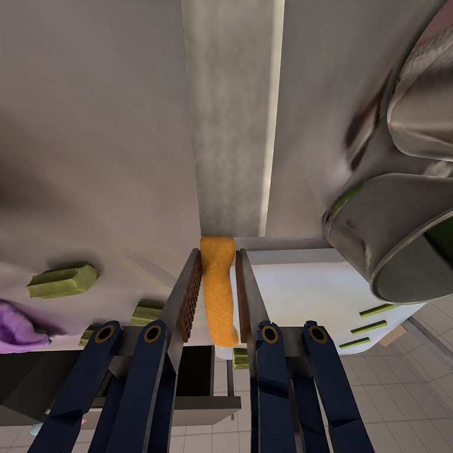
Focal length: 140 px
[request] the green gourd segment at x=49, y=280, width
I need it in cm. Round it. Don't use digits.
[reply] four centimetres
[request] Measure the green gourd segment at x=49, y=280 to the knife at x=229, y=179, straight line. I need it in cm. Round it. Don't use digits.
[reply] twenty-eight centimetres
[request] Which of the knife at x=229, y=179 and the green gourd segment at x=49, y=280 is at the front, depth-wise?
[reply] the knife
